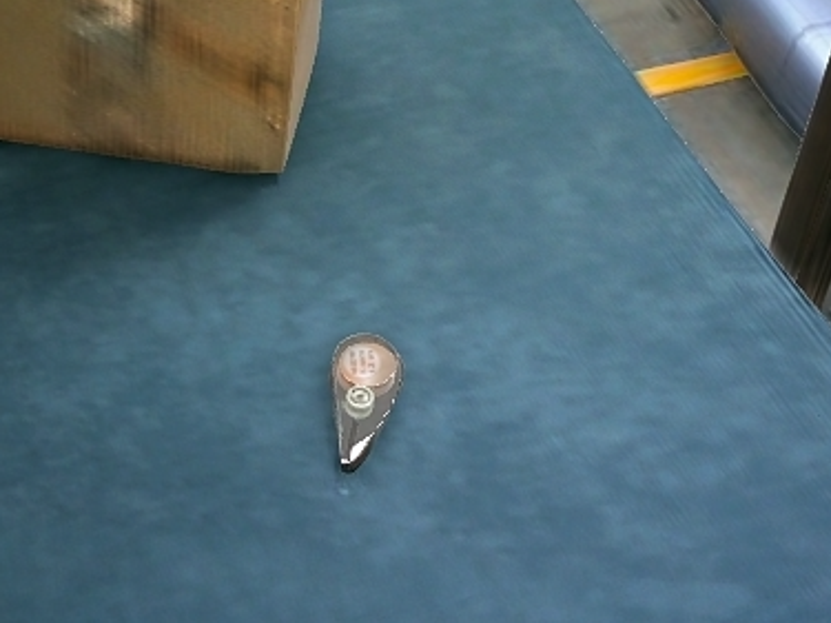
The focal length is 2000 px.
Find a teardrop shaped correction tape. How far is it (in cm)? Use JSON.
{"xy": [364, 384], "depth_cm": 110.3}
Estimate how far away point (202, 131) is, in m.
1.195
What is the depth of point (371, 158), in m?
1.245
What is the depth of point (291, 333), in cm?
113.7
